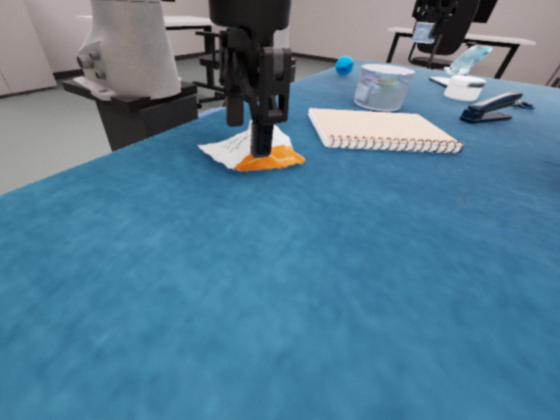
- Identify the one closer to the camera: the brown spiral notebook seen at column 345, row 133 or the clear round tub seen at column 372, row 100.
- The brown spiral notebook.
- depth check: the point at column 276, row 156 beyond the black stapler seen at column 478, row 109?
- No.
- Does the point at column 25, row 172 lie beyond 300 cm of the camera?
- No.
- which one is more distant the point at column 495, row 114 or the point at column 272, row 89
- The point at column 495, row 114.
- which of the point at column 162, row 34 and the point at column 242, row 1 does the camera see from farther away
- The point at column 162, row 34.
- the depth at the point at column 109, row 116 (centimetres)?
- Around 48.2 cm.
